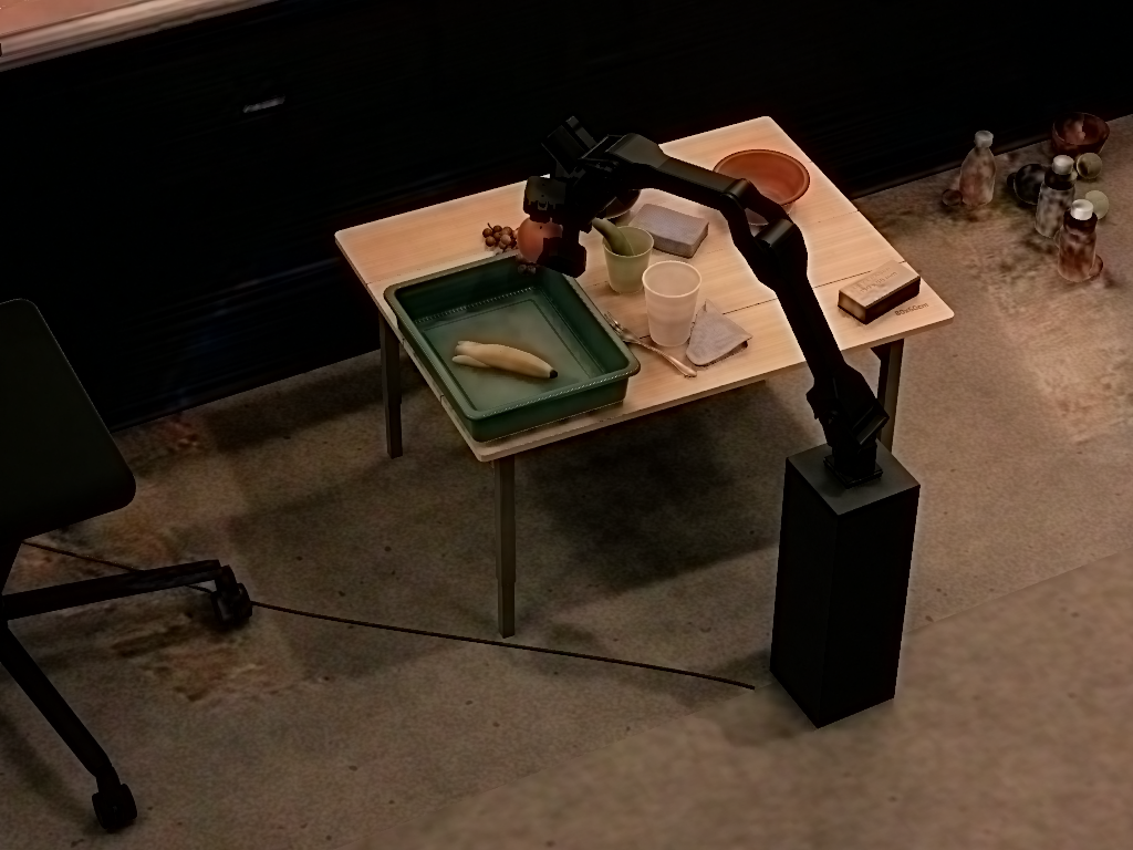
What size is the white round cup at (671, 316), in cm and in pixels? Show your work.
Real size ≈ 12.9 cm
Opposite edges: (671, 261), (671, 346)
Size in pixels = 346 - 261 = 85 px
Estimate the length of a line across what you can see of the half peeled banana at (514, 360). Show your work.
Real size ≈ 15.3 cm
Opposite edges: (454, 350), (551, 367)
Size in pixels = √((551 - 454)² + (367 - 350)²) = 98 px
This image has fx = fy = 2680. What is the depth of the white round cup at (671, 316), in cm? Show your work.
Depth = focal length × real size / size in pixels = 2680 × 12.9 / 85 = 406.7 cm
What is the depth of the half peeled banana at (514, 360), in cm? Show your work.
Depth = focal length × real size / size in pixels = 2680 × 15.3 / 98 = 418.4 cm
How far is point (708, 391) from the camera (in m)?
4.01
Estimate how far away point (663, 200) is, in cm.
436.5
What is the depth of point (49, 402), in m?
3.90
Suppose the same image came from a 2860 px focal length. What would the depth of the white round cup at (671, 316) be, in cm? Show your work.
Depth = focal length × real size / size in pixels = 2860 × 12.9 / 85 = 434.0 cm
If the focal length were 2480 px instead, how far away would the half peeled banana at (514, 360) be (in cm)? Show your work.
Depth = focal length × real size / size in pixels = 2480 × 15.3 / 98 = 387.2 cm
